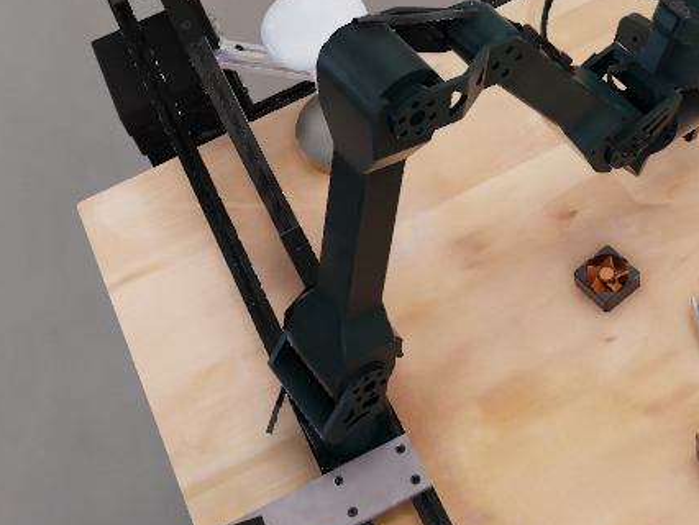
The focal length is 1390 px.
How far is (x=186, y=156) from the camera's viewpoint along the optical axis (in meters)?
1.34

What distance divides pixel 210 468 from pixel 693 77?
1.673ft

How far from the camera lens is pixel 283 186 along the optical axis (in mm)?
1327

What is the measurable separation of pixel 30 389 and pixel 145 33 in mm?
959

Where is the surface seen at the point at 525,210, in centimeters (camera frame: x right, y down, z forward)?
(16.0, -4.7, 125.4)

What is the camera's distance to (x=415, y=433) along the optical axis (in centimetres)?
116.5

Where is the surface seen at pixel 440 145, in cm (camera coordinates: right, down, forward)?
(8.6, -11.1, 131.3)

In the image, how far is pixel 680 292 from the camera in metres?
1.18

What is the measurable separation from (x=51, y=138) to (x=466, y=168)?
1.42m

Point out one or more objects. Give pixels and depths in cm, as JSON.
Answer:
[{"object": "cooling fan", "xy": [586, 278], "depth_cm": 120.1}]

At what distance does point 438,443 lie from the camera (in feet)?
3.79

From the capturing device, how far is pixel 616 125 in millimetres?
1026

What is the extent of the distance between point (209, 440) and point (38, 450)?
1082 mm

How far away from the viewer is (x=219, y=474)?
118.4cm

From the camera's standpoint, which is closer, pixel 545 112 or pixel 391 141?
pixel 391 141

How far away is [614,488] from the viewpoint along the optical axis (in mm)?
1104

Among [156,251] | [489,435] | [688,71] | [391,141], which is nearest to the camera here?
[391,141]

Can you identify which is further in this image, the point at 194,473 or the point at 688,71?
the point at 194,473
